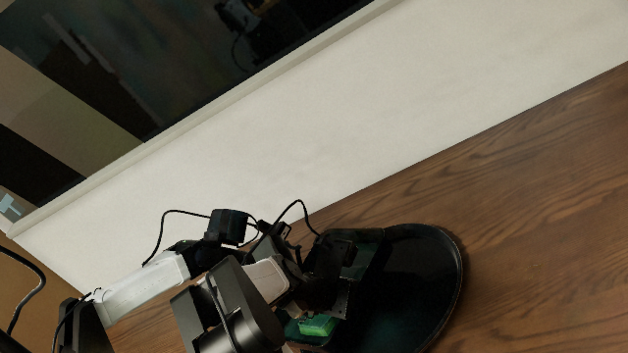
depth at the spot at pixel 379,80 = 1.4 m
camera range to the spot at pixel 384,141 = 1.5 m
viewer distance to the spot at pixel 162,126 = 1.6 m
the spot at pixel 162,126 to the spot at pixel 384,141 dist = 0.5 m
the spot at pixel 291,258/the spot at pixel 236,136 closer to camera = The spot at pixel 291,258
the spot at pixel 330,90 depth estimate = 1.4 m
